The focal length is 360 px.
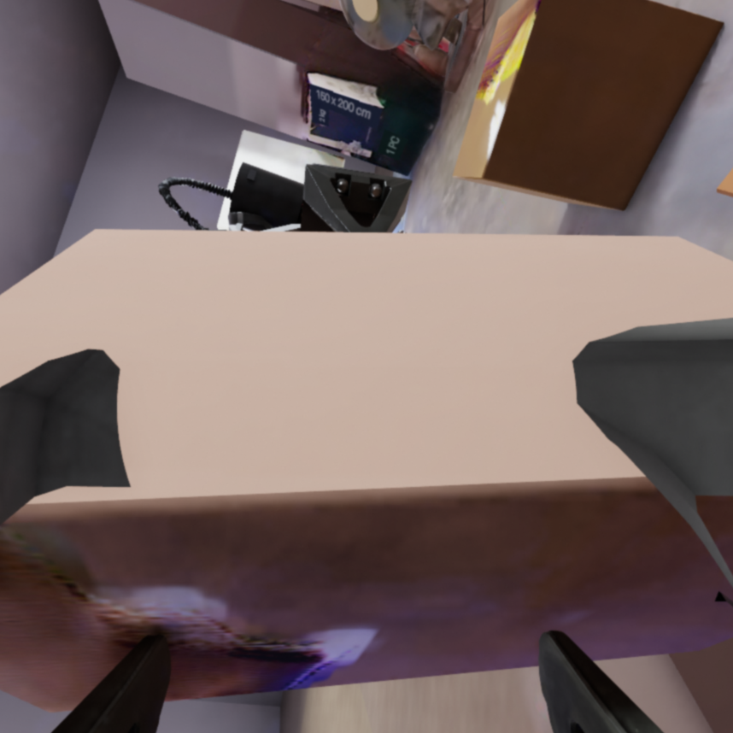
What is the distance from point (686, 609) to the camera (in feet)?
0.402

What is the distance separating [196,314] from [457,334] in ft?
0.247

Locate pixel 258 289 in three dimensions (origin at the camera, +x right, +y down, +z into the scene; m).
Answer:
(-0.036, -0.026, 0.116)

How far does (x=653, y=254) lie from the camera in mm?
165

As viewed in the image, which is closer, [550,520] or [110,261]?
[550,520]

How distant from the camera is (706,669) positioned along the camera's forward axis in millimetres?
337

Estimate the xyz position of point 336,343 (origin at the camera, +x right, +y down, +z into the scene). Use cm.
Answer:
(-0.9, -0.7, 9.6)

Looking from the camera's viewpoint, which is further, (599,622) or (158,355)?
(599,622)

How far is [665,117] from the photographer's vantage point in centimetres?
48.2

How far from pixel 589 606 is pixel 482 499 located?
0.250ft

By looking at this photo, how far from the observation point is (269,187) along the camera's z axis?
0.298m

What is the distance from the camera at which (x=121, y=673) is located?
80 mm

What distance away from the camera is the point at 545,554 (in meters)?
0.085

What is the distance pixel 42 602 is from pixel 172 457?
0.048 metres

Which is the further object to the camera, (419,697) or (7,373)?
(419,697)

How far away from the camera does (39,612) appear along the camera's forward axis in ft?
0.259

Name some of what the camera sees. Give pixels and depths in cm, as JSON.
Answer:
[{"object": "cardboard box", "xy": [565, 58], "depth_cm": 43.9}]

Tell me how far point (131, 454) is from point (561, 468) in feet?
0.261
